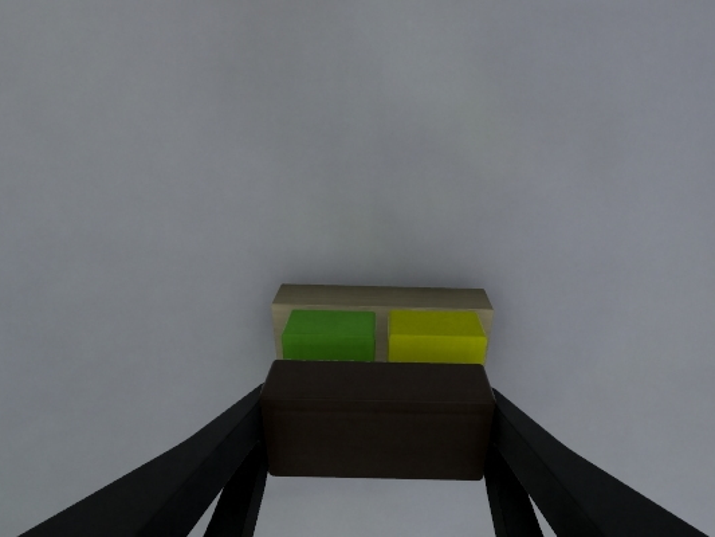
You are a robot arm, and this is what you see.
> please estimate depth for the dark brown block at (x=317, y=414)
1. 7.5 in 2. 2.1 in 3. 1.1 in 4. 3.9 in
4
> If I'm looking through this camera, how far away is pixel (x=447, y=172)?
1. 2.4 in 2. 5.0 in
2
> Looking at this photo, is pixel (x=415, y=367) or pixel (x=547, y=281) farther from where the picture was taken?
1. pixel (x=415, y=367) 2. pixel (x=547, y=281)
2
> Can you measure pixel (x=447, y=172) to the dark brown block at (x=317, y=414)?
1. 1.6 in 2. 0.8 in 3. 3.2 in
3
